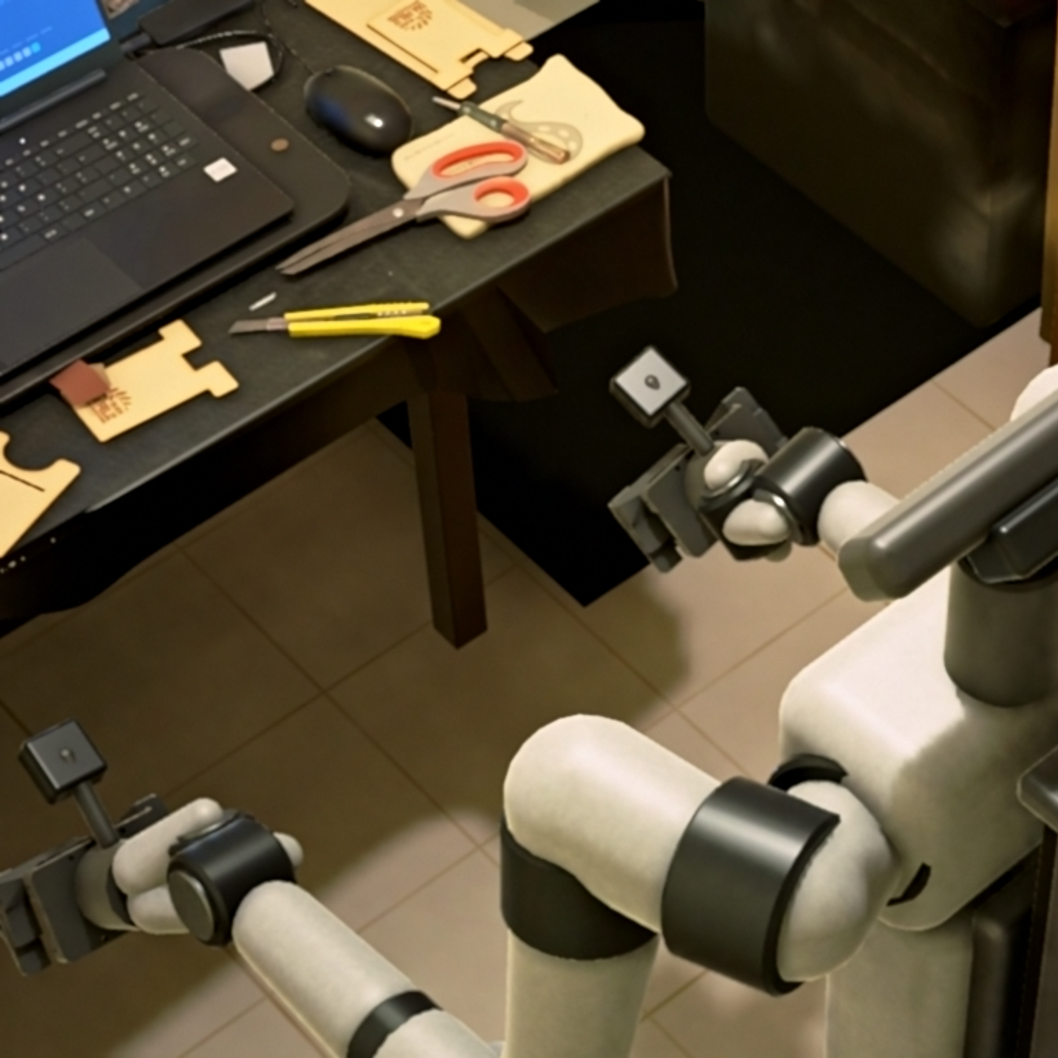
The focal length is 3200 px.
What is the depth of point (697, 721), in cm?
311.1
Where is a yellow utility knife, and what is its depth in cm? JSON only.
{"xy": [387, 317], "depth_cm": 243.3}
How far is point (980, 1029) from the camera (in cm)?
171.2
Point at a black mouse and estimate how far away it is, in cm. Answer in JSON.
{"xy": [385, 115], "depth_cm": 254.6}
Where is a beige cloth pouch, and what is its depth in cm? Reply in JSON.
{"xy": [564, 99], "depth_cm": 258.7}
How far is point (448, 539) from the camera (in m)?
3.046
